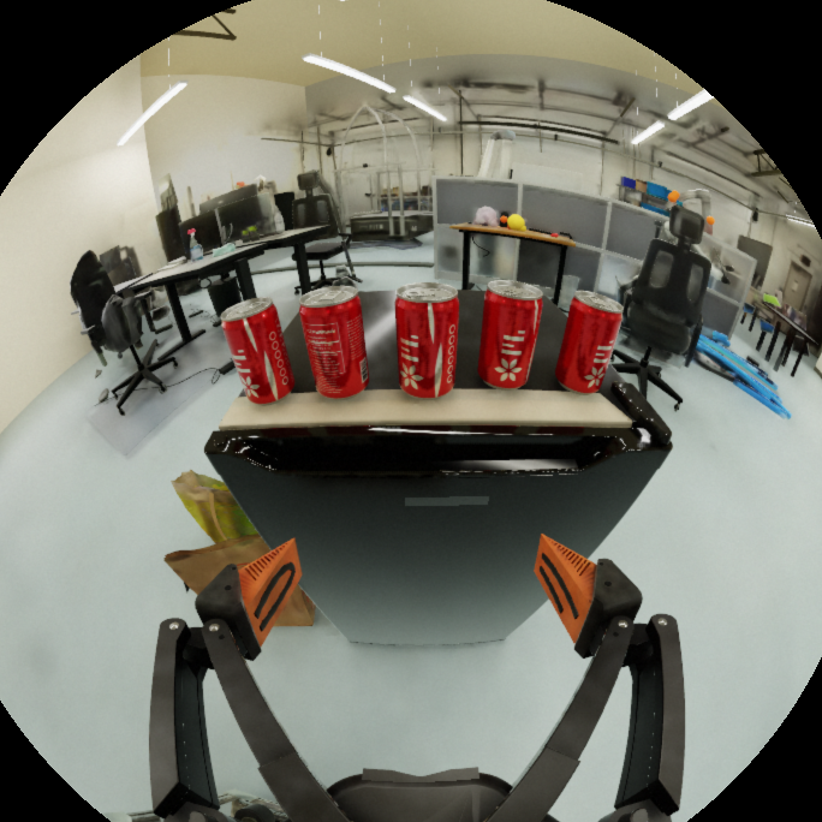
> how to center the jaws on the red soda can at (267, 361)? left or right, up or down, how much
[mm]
140 millimetres to the left, 113 millimetres up
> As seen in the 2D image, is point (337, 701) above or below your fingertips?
below
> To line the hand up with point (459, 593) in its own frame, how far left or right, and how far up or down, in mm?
77 millimetres to the right, 244 millimetres down
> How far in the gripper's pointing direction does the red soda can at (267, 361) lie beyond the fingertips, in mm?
114 millimetres
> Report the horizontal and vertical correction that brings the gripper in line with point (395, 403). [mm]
20 millimetres to the left, 68 millimetres up
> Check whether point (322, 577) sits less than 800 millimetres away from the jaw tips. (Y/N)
Y
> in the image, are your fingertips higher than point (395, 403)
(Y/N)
N
